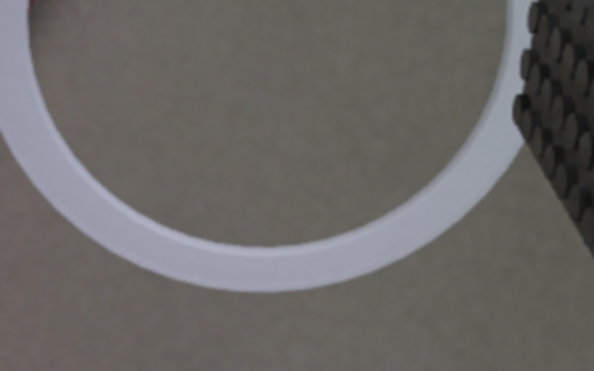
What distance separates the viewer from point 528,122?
0.102m

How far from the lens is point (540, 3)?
101mm

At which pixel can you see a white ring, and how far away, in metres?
(498, 139), 0.110 metres

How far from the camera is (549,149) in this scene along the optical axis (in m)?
0.095

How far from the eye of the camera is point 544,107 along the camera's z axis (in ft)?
0.319
